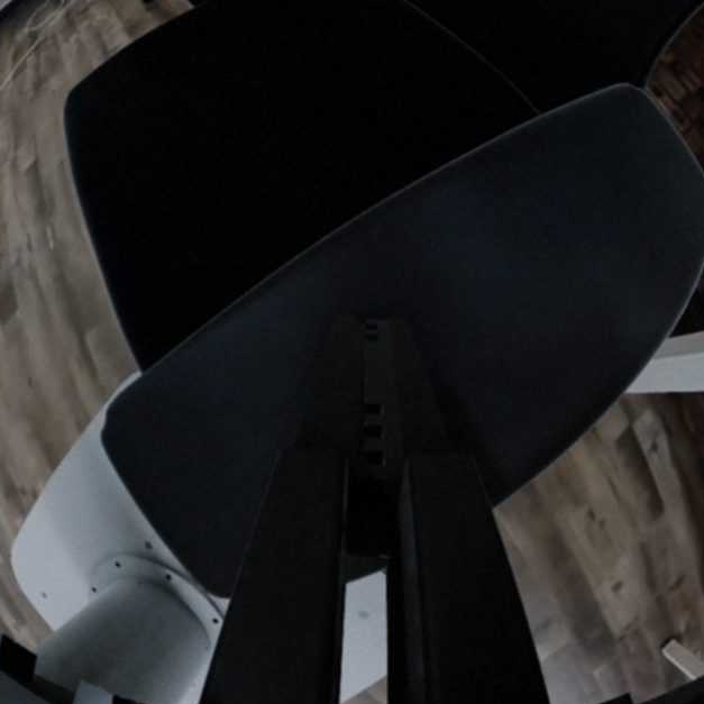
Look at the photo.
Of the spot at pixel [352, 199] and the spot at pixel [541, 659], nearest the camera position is the spot at pixel [352, 199].
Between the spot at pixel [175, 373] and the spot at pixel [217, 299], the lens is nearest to the spot at pixel [175, 373].
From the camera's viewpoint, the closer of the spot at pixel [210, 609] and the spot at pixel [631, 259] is the spot at pixel [631, 259].
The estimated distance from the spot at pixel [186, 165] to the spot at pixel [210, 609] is 20.9 in.
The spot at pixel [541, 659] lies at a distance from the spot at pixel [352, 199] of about 44.8 in.
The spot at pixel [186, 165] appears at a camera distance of 12.0 in.
